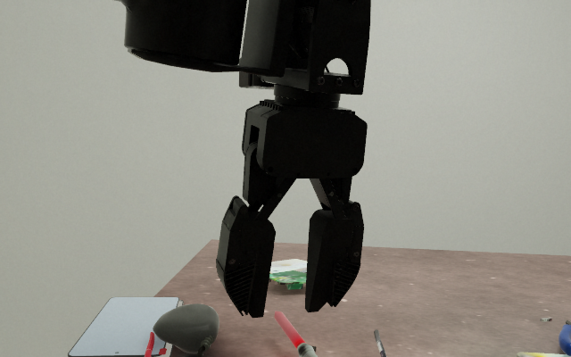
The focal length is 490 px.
What's farther from the viewpoint: the test probe at pixel column 293, row 336 or the spot at column 334, row 74?
Answer:
The test probe at pixel column 293, row 336.
Of the two, the spot at column 341, row 262 and the green circuit board at pixel column 299, row 278, which one is farther back?
Answer:
The green circuit board at pixel column 299, row 278.
What's the camera depth reading for the dark grey corded teardrop at pixel column 186, row 325?
Answer:
41.0 cm.
Is the spot at column 112, row 309 set back farther from the camera than the spot at column 303, row 105? (yes/no)
Answer:
Yes.
